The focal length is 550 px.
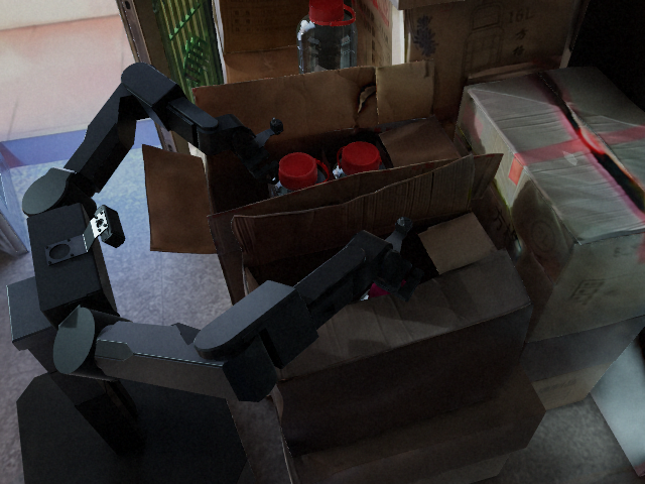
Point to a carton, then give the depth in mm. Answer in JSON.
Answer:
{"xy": [561, 387], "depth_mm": 1803}

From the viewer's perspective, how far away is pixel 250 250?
1.179 meters

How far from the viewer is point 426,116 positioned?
1.619 meters

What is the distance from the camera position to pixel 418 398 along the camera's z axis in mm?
1307

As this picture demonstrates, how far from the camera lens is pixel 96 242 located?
47.32 inches

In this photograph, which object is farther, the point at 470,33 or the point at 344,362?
the point at 470,33

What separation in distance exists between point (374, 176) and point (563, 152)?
48.7 cm

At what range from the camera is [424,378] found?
1.218 meters

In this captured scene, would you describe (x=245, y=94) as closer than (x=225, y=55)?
Yes

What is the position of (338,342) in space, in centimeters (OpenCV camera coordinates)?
(3.1, 19.7, 109.0)

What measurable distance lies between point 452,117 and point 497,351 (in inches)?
31.25

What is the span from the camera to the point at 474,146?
60.42 inches

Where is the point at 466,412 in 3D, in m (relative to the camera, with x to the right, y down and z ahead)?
(0.363, 0.431, 1.398)

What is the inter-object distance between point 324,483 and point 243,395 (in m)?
0.652

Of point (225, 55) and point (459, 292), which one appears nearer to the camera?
point (459, 292)

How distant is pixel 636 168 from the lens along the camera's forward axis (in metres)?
1.282

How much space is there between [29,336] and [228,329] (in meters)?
0.565

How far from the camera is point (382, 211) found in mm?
1207
